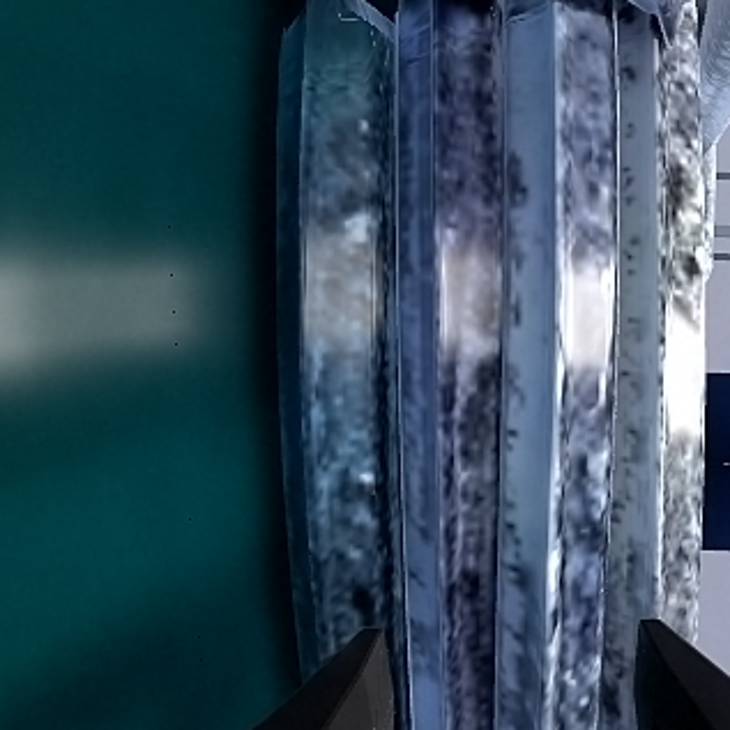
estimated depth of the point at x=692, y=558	0.133 m
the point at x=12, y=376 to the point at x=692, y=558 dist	0.112 m
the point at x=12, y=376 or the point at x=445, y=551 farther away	The point at x=445, y=551
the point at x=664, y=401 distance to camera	0.130 m
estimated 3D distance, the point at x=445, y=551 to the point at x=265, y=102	0.082 m
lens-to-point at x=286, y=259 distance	0.136 m
